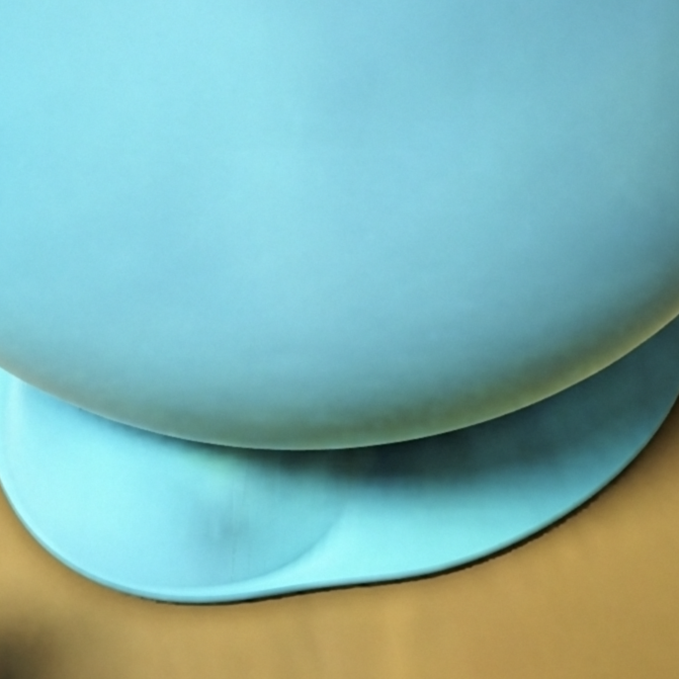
**Question:** So how far away from us is the spot at pixel 676,445 in this picture?
**Answer:** 106 mm.

**Question:** distance from camera to the spot at pixel 428,173?
**Answer:** 56 mm.

**Question:** What is the Euclidean distance between the spot at pixel 428,173 and the spot at pixel 418,676?
**Answer:** 56 mm.

**Question:** closer to camera: the spot at pixel 418,676 or the spot at pixel 597,208?
**Answer:** The spot at pixel 597,208.

**Question:** Report the point-to-point distance between the spot at pixel 302,619 and the spot at pixel 570,625.
**Answer:** 28 mm.

**Question:** So how far away from us is the spot at pixel 302,619 in this picture?
**Answer:** 93 mm.

**Question:** Let me know the depth of the spot at pixel 650,427.
**Answer:** 104 mm.

